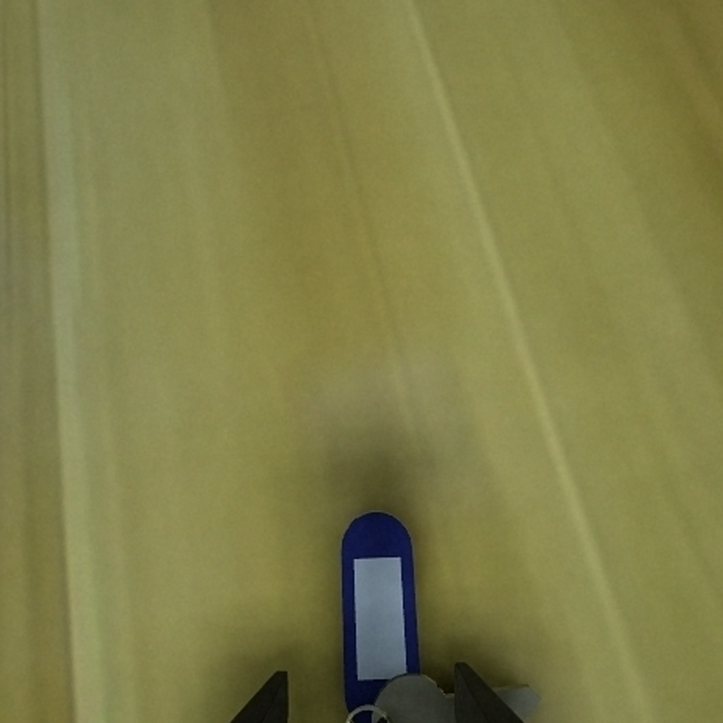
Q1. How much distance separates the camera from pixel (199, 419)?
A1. Somewhere near 14.0 cm.

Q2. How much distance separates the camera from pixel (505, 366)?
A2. Somewhere near 13.8 cm.

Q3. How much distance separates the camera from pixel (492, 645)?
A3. Somewhere near 11.8 cm.

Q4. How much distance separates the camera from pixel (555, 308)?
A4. Somewhere near 14.2 cm.

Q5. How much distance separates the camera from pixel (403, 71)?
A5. Somewhere near 17.0 cm.

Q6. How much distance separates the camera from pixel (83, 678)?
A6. Somewhere near 12.2 cm.

